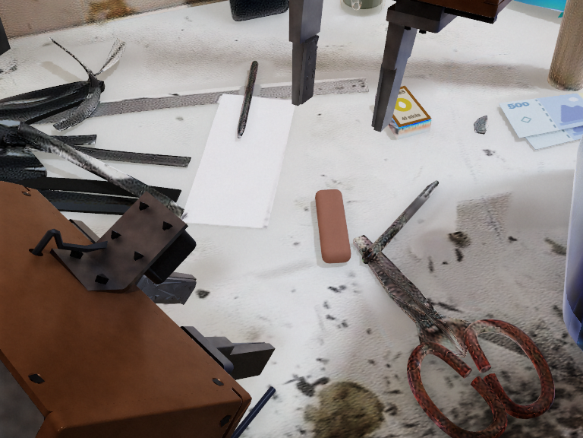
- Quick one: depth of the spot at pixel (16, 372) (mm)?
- 176 mm
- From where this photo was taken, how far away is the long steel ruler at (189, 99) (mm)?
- 705 mm
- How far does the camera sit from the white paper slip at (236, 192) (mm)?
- 603 mm
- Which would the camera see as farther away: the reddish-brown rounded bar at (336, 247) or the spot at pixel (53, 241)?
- the reddish-brown rounded bar at (336, 247)
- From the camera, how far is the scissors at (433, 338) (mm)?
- 489 mm
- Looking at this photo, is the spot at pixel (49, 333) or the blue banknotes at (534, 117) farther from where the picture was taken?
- the blue banknotes at (534, 117)
